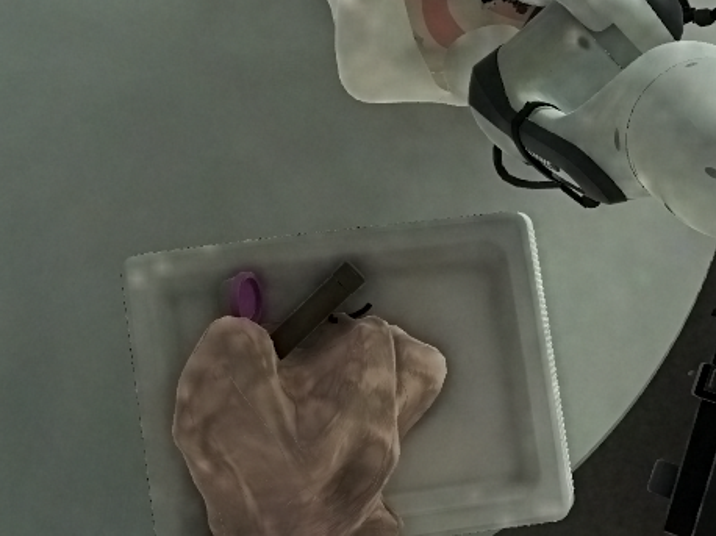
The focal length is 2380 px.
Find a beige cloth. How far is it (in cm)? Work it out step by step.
Location: (247, 436)
Endpoints: (173, 424), (414, 424)
Size in pixels = 414 - 173 = 241 px
True size: about 20.5 cm
Depth = focal length * true size / size in pixels = 2380 * 20.5 / 241 = 202.4 cm
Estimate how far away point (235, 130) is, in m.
2.172
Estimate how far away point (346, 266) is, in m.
1.977
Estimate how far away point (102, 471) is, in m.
2.131
